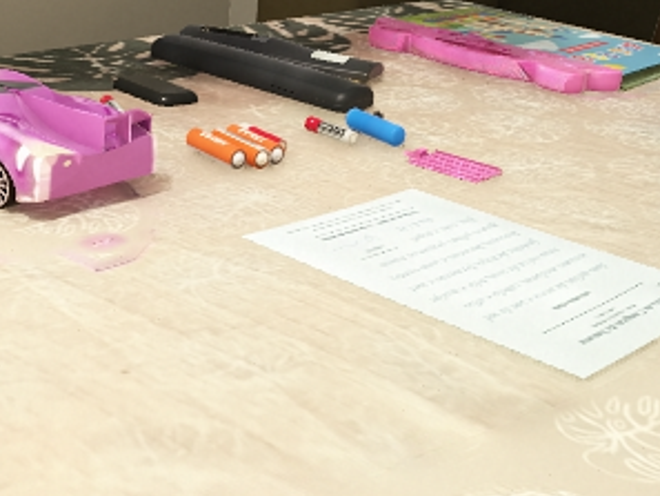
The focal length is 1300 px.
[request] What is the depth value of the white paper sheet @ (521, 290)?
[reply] Approximately 26.4 in.
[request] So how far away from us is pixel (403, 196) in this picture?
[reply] Approximately 31.4 in.
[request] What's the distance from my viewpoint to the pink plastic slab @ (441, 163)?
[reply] Approximately 34.2 in.
